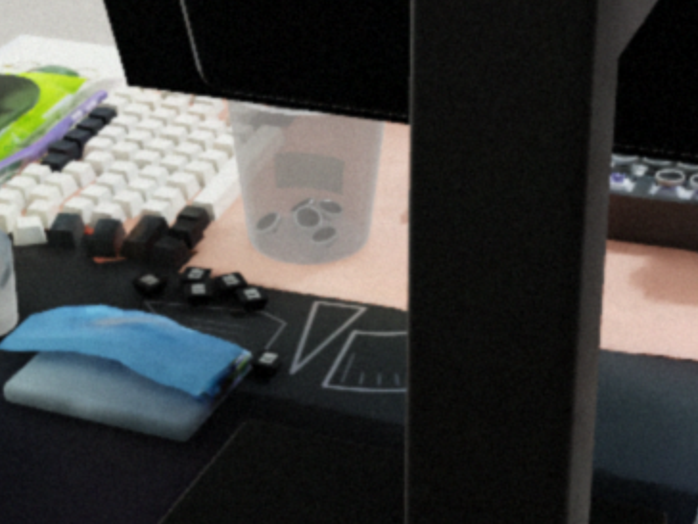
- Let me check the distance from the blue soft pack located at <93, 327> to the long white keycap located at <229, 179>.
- ~205 millimetres
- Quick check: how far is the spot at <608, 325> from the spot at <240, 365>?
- ~196 millimetres
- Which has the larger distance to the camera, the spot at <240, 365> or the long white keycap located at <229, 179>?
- the long white keycap located at <229, 179>
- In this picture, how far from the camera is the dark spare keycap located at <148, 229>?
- ~1138 millimetres
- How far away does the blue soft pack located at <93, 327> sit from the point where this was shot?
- ~1016 millimetres
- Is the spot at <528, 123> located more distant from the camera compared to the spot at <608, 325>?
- nope
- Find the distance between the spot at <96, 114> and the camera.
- ~1280 millimetres
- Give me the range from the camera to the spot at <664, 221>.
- ~1131 millimetres
